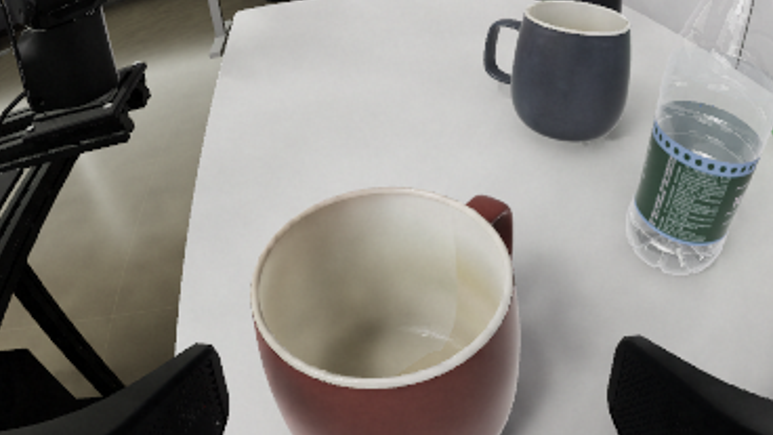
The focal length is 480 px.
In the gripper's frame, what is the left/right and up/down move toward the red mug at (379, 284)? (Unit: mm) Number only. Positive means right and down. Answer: [-16, 16]
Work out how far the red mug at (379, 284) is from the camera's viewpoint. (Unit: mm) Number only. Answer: 207
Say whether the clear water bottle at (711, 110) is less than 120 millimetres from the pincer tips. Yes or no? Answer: No
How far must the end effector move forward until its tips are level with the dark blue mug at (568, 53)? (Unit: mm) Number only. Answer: 212
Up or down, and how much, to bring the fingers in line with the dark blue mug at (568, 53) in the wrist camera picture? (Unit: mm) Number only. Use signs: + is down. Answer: -90
